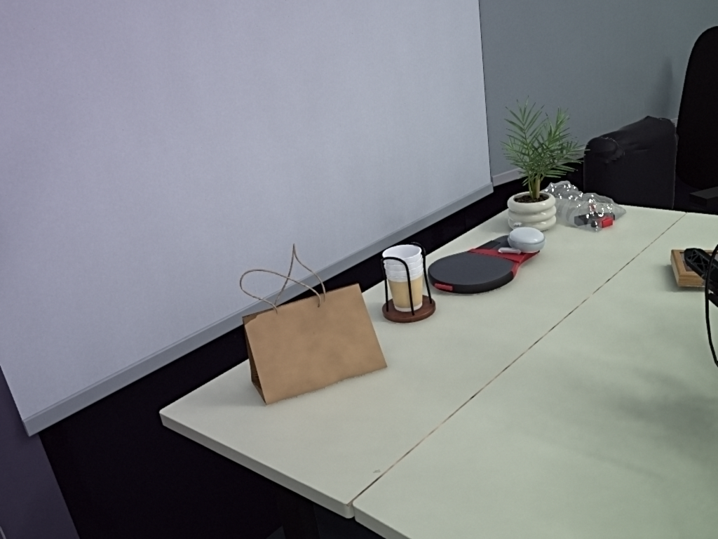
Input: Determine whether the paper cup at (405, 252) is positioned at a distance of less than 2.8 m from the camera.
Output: yes
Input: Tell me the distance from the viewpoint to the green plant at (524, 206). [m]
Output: 1.55 m
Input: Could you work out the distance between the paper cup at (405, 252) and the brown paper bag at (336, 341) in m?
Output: 0.28 m
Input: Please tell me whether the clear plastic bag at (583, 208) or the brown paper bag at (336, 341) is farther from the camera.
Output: the clear plastic bag
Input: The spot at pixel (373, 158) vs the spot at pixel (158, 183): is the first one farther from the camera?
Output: yes
